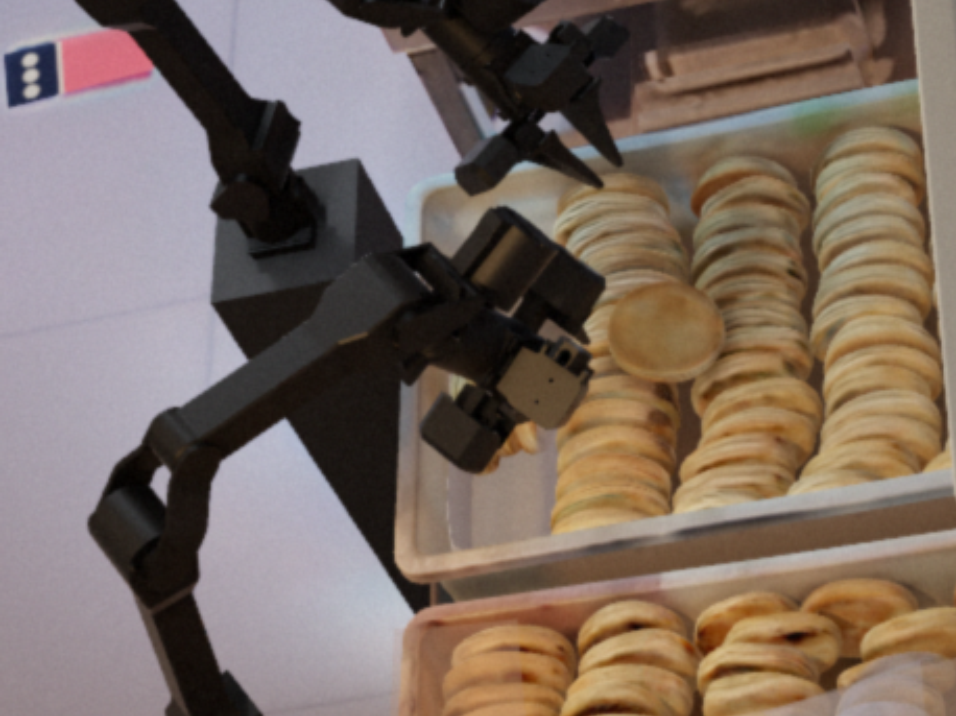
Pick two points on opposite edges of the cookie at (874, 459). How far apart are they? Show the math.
Actual span ≈ 8.2 cm
Opposite edges: (814, 459), (916, 459)
Apparent span = 916 - 814 = 102 px
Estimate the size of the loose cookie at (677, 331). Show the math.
Actual span ≈ 9.8 cm
Opposite edges: (607, 331), (725, 331)
Apparent span = 725 - 607 = 118 px
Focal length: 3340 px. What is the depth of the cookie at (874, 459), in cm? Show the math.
Distance = focal length · actual span / apparent span = 3340 · 8.2 / 102 = 268.5 cm
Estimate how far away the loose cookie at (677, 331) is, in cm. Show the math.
Distance = focal length · actual span / apparent span = 3340 · 9.8 / 118 = 277.4 cm
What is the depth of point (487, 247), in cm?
248.8
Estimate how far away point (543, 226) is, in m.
2.98
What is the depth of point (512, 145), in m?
2.75
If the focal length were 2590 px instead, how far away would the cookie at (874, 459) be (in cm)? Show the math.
Distance = focal length · actual span / apparent span = 2590 · 8.2 / 102 = 208.2 cm
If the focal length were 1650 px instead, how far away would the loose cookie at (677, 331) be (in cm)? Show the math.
Distance = focal length · actual span / apparent span = 1650 · 9.8 / 118 = 137.0 cm
